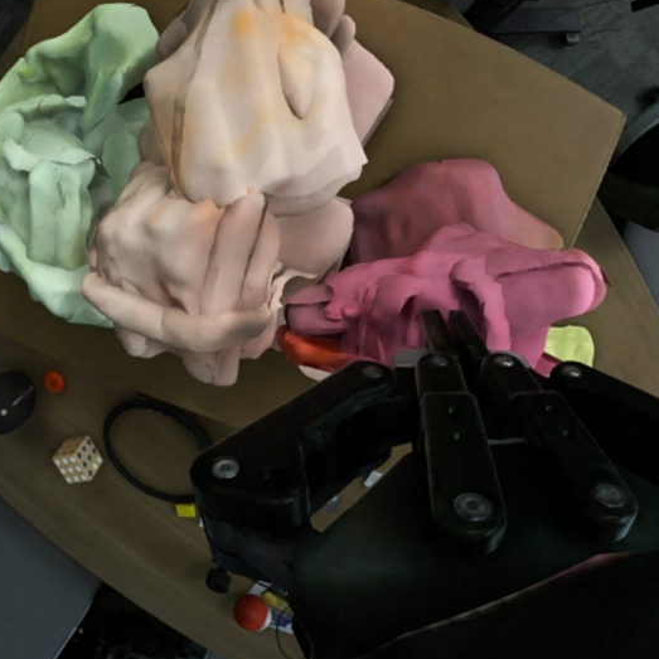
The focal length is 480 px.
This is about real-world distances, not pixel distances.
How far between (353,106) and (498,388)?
22.4 cm

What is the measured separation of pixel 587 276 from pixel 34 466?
95.9cm

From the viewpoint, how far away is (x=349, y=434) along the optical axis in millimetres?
124

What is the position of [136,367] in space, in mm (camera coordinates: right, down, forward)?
(-162, 31, 377)

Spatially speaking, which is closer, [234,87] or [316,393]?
[316,393]

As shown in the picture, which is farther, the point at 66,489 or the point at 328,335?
the point at 66,489

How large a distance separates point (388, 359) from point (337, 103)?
0.13 metres

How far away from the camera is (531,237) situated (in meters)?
0.28

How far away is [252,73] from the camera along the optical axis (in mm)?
190

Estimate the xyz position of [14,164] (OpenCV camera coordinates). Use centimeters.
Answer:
(-18.2, -9.6, 22.4)

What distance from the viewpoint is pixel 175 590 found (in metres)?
0.89

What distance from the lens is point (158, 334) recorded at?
0.770 ft

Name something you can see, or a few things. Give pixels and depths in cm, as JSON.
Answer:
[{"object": "cube", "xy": [85, 463], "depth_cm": 70.4}]

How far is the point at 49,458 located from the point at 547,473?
3.005 ft

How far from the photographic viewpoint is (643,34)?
97.7cm

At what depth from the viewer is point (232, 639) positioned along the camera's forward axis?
94.8cm

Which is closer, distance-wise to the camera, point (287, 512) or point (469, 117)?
point (287, 512)

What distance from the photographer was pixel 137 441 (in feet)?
2.40
